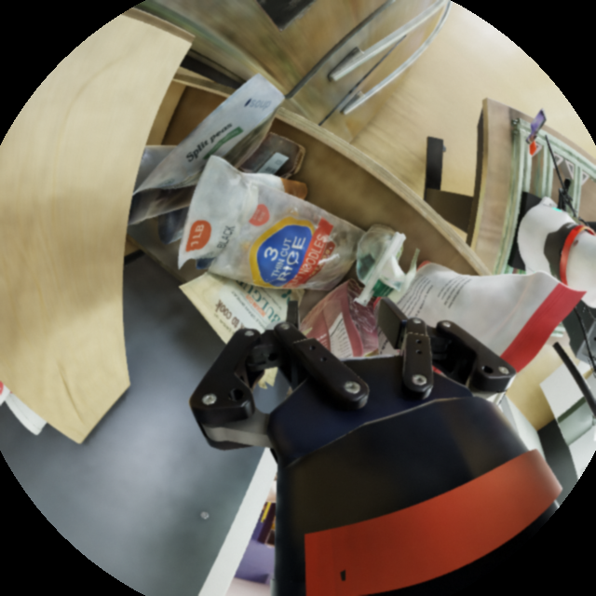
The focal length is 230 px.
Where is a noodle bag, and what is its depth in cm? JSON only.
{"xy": [275, 243], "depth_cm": 28.0}
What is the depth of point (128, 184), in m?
0.081
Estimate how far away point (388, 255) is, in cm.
26.4
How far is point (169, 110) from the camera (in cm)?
29.2
